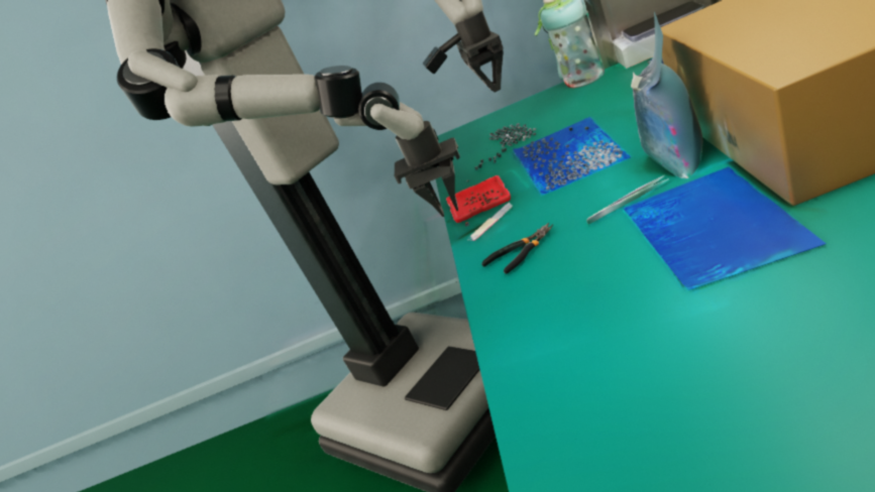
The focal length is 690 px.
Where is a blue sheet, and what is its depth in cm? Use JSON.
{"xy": [741, 228], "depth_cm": 81.0}
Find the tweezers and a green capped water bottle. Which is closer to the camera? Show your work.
Tweezers: pixel (610, 209), depth ≈ 96.0 cm
Green capped water bottle: pixel (583, 66), depth ≈ 140.0 cm
Compare the depths: 96.0 < 140.0
Answer: tweezers
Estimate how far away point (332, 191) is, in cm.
192.9
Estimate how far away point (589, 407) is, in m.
0.674
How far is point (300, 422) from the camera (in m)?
2.182
